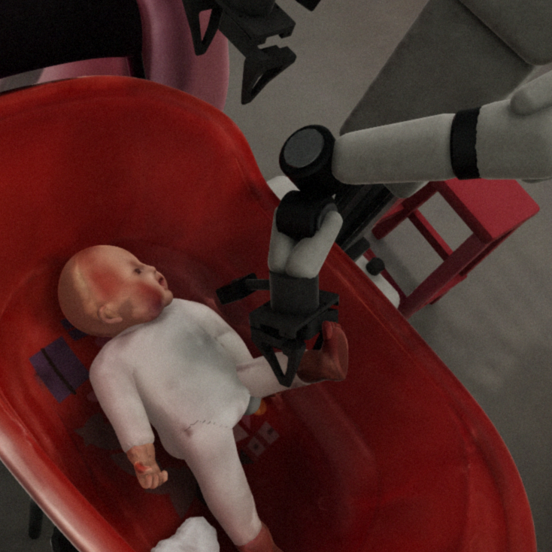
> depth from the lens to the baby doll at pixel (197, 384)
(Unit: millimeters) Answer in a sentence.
From the look of it, the baby doll at pixel (197, 384) is 642 mm from the camera.
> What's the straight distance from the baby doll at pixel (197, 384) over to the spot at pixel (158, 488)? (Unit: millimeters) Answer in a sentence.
The estimated distance from the spot at pixel (158, 488) to the baby doll at pixel (197, 384) is 139 mm.
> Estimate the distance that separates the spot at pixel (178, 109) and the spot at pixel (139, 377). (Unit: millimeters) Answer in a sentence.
The spot at pixel (178, 109) and the spot at pixel (139, 377) sit about 346 mm from each other.
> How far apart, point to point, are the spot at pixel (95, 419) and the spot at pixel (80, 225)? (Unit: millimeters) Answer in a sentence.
In the real scene, the spot at pixel (95, 419) and the spot at pixel (80, 225) are separated by 260 mm, point to point.
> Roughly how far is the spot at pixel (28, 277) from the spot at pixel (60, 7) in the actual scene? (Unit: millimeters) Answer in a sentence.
Measured point to point, the spot at pixel (28, 277) and the spot at pixel (60, 7) are 329 mm apart.
